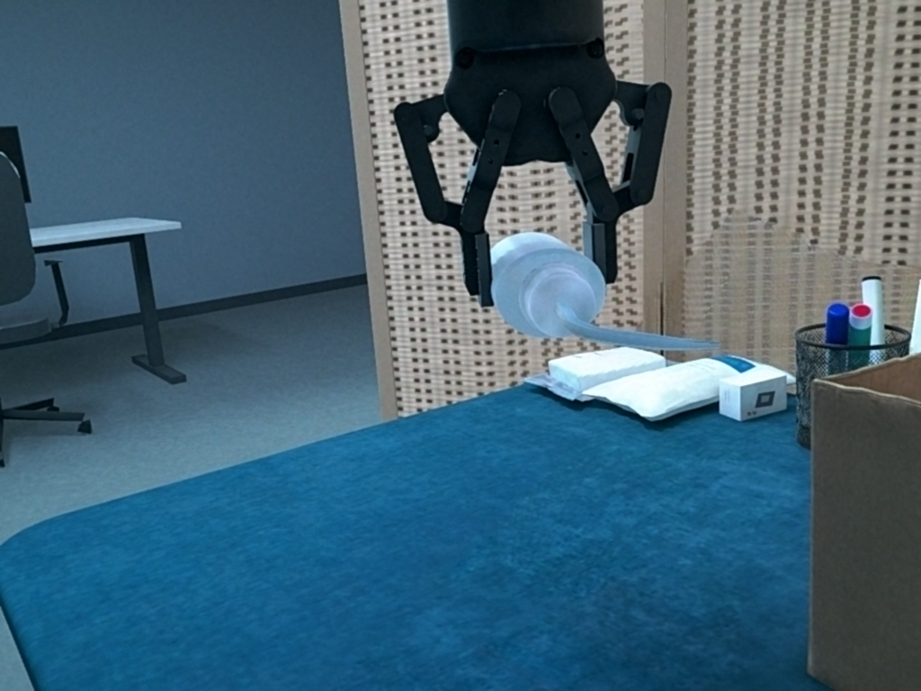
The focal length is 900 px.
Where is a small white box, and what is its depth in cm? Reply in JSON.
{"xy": [741, 394], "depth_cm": 82.4}
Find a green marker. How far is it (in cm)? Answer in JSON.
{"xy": [856, 327], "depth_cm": 69.0}
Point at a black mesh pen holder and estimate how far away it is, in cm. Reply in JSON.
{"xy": [800, 351], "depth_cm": 73.9}
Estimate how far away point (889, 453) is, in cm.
38.6
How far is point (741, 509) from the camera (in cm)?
64.7
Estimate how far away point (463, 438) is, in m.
0.84
